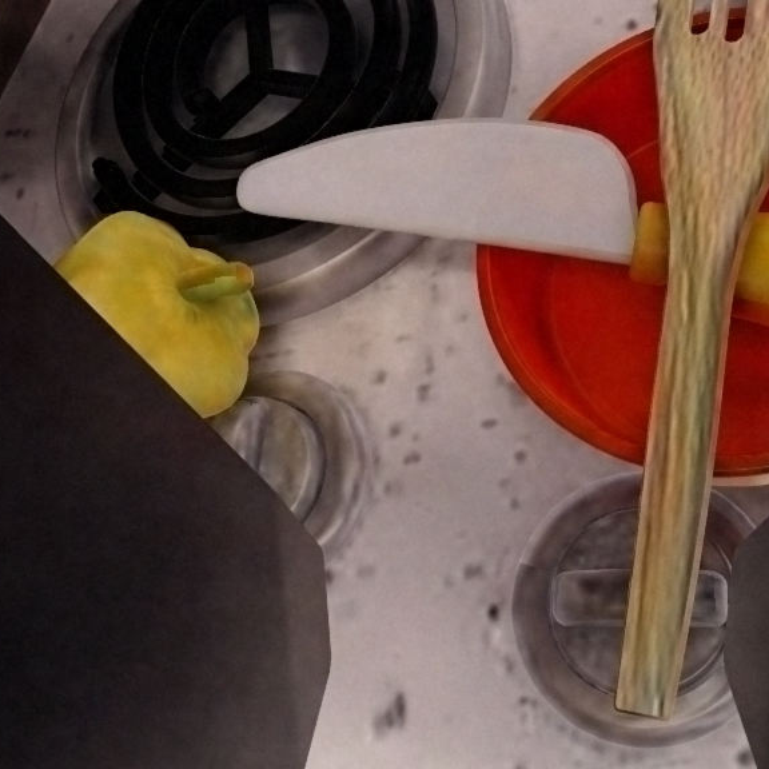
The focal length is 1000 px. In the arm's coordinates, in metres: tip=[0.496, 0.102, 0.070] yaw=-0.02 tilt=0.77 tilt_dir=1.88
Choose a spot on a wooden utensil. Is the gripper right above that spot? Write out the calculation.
Wooden utensil: pixel (704, 123)
Where the gripper would land: (659, 667)
Error right in the image ≈ 0.012 m
Error up in the image ≈ 0.092 m
Image right, in the arm's axes = (cos(yaw), sin(yaw)) = (cos(-0.02), sin(-0.02)) = (1.000, -0.020)
Image up, in the arm's axes = (-sin(yaw), cos(yaw)) = (0.020, 1.000)
Move = error right × image right + error up × image up = 0.012 × (1.000, -0.020) + 0.092 × (0.020, 1.000) = (0.014, 0.092) m
Goal = tip + move = (0.496, 0.102) + (0.014, 0.092) = (0.510, 0.194) m
Length of the move = √(0.014² + 0.092²) = 0.093 m
Lined up (within 0.02 m)? 0.093 ≥ 0.02, so no
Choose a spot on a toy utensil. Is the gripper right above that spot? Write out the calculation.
Toy utensil: pixel (463, 192)
Where the gripper would land: (659, 667)
Error right in the image ≈ -0.033 m
Error up in the image ≈ 0.085 m
Image right, in the arm's axes = (cos(yaw), sin(yaw)) = (cos(-0.02), sin(-0.02)) = (1.000, -0.020)
Image up, in the arm's axes = (-sin(yaw), cos(yaw)) = (0.020, 1.000)
Move = error right × image right + error up × image up = -0.033 × (1.000, -0.020) + 0.085 × (0.020, 1.000) = (-0.031, 0.086) m
Goal = tip + move = (0.496, 0.102) + (-0.031, 0.086) = (0.465, 0.188) m
Length of the move = √((-0.031)² + 0.086²) = 0.091 m
Lined up (within 0.02 m)? 0.091 ≥ 0.02, so no
